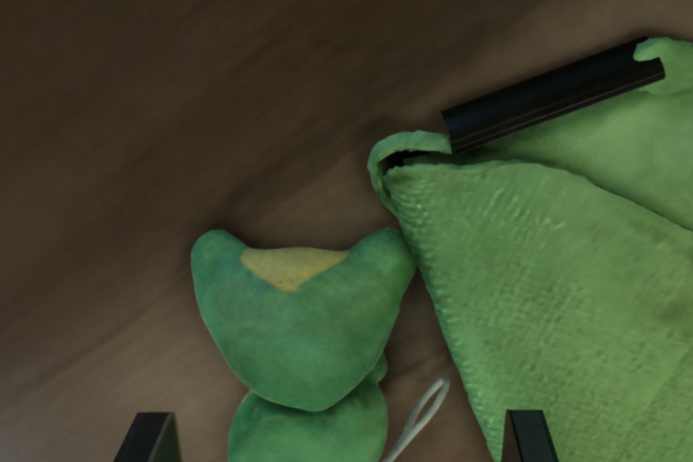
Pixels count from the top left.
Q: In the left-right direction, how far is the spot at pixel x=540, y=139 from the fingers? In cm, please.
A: 4 to the right
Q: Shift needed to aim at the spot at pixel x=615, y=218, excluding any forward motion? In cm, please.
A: 6 to the right / 4 up
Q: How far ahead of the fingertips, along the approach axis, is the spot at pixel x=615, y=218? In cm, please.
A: 3
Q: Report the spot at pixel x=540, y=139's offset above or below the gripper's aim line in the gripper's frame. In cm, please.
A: 6 up
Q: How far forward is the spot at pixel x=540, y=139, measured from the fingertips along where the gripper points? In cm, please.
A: 3
